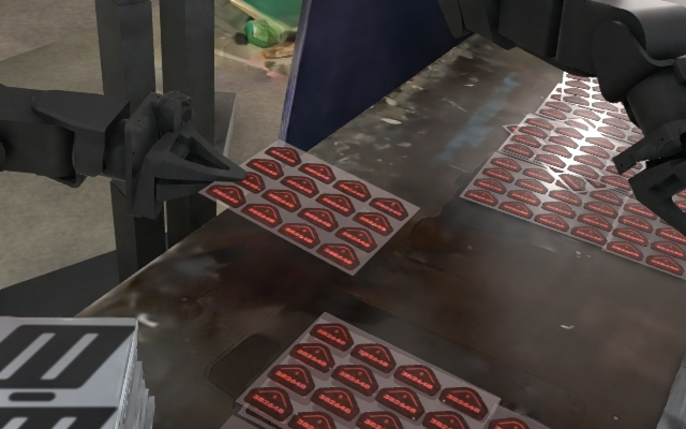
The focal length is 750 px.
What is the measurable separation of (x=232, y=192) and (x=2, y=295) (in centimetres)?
96.1

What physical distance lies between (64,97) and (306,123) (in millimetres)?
894

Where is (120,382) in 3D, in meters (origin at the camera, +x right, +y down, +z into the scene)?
(-0.127, 0.096, 0.427)

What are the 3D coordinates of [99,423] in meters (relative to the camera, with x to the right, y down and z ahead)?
(-0.131, 0.112, 0.403)

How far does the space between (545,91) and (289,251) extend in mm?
544

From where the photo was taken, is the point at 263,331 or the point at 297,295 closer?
the point at 263,331

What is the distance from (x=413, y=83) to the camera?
41.76 inches

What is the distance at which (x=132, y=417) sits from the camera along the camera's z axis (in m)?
0.439

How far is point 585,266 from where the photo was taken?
2.428 ft

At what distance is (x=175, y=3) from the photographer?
1.028m

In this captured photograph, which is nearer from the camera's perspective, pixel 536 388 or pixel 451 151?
pixel 536 388

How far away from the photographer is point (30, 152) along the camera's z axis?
677mm

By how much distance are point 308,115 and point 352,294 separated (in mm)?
913

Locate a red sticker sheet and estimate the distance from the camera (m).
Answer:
(343, 230), 0.653 m

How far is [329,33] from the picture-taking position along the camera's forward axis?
4.587 feet

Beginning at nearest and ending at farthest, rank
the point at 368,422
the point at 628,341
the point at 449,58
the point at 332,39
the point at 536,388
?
the point at 368,422
the point at 536,388
the point at 628,341
the point at 449,58
the point at 332,39

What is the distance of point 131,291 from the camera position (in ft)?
2.124

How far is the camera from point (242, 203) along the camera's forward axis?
0.660m
